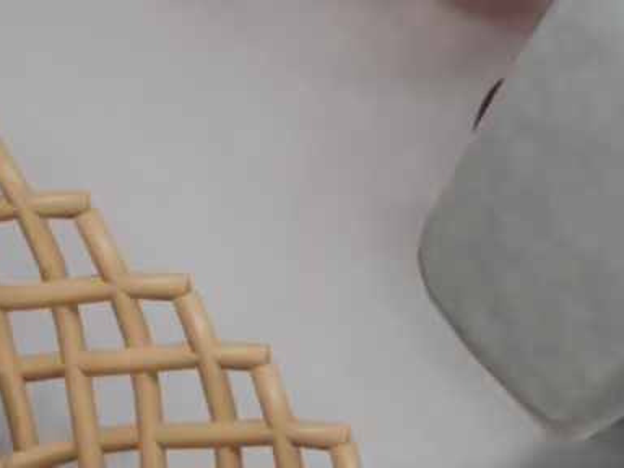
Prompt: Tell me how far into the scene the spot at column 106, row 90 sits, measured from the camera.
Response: The camera sees the spot at column 106, row 90 at a depth of 50.2cm.

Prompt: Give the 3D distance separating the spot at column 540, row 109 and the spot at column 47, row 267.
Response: The estimated distance from the spot at column 47, row 267 to the spot at column 540, row 109 is 7.8cm.

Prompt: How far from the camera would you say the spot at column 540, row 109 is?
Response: The spot at column 540, row 109 sits 37.4cm from the camera.

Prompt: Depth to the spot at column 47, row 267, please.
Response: Measured from the camera, the spot at column 47, row 267 is 40.4cm away.

